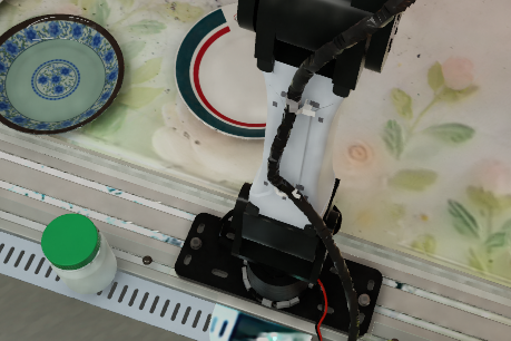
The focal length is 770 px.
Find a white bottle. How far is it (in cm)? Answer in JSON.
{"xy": [102, 270], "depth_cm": 70.7}
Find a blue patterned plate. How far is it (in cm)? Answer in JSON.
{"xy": [43, 59], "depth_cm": 85.2}
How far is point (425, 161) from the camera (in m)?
0.836
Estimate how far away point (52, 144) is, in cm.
83.6
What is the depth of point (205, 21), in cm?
87.4
